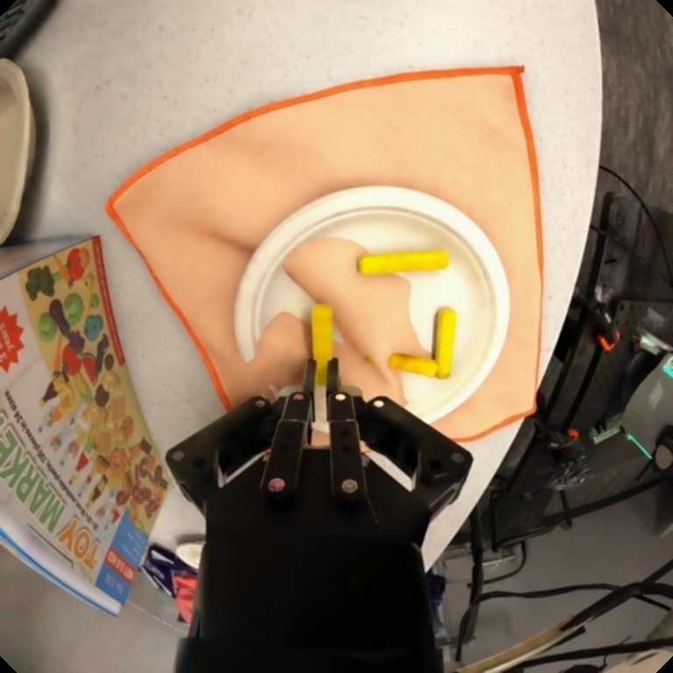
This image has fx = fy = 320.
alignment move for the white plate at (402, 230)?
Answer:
Right by 4.7 cm, up by 8.6 cm
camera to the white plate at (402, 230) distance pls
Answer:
17.6 cm
